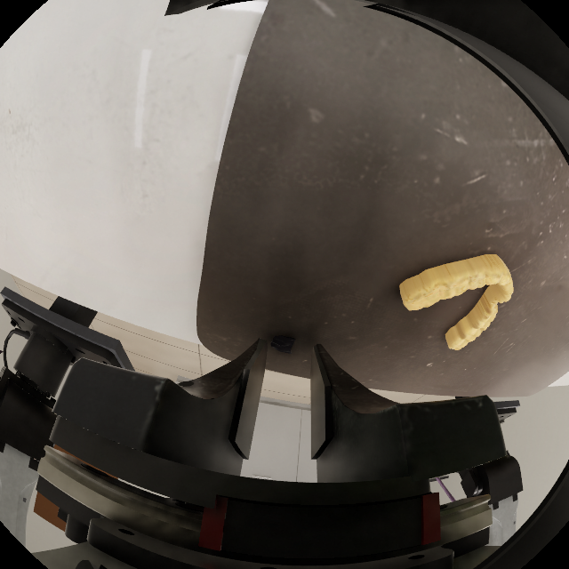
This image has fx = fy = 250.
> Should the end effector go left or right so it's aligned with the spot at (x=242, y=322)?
left
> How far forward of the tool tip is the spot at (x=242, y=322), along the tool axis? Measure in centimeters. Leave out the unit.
0.6
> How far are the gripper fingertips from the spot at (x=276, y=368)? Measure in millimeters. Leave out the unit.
50
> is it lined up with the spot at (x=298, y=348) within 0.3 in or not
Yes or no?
No.
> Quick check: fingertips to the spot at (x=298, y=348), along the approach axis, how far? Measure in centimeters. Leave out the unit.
0.6
